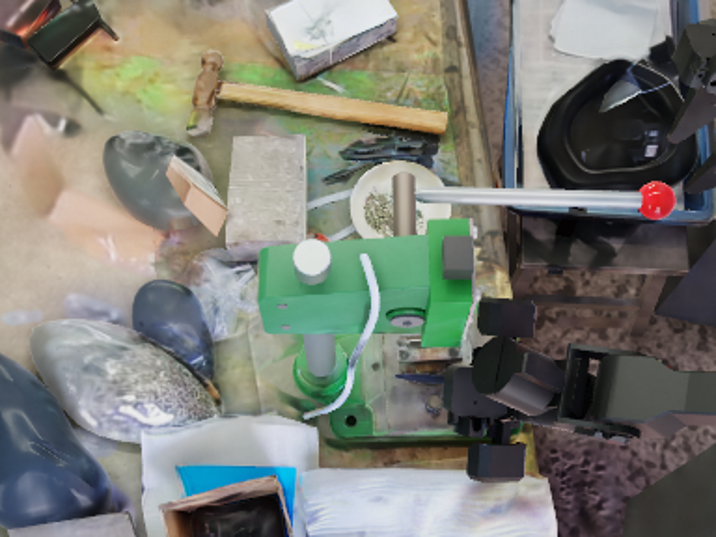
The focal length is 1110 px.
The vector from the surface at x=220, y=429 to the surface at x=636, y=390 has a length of 1.6 feet.
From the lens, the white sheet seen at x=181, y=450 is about 4.0 feet away.
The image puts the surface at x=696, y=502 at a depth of 4.5 feet.
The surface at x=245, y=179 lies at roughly 4.3 feet from the camera.
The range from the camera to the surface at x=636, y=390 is 3.2 feet.
